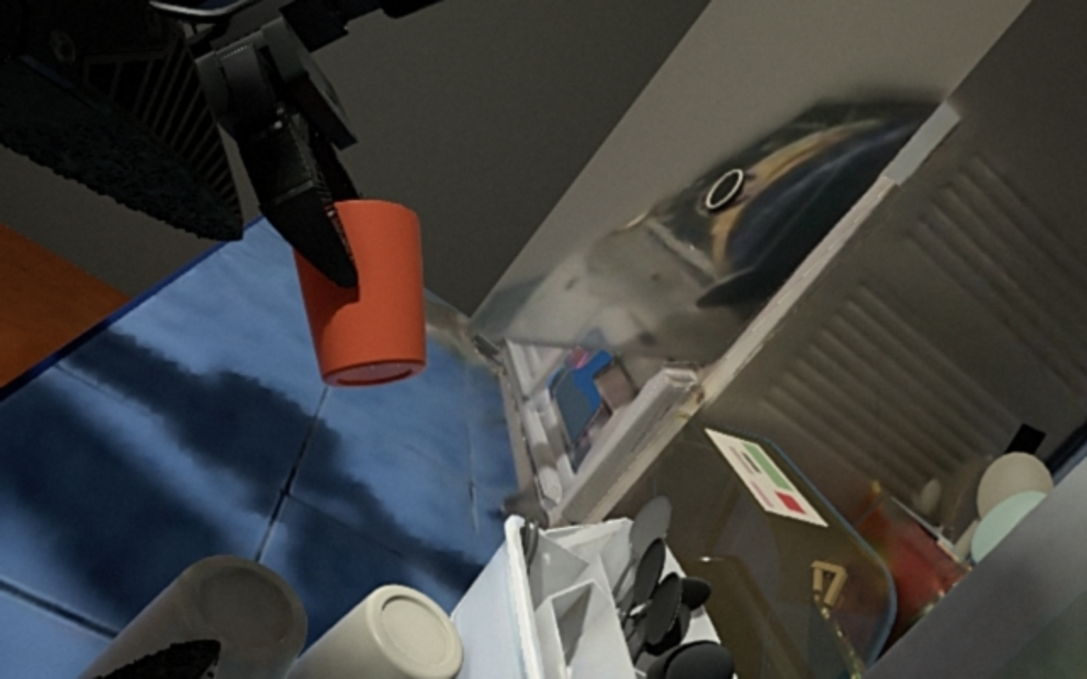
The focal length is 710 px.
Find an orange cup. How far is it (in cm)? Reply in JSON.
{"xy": [371, 314], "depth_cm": 35.0}
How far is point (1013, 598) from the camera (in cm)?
11.1
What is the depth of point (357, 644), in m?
0.294
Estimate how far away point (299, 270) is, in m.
0.367
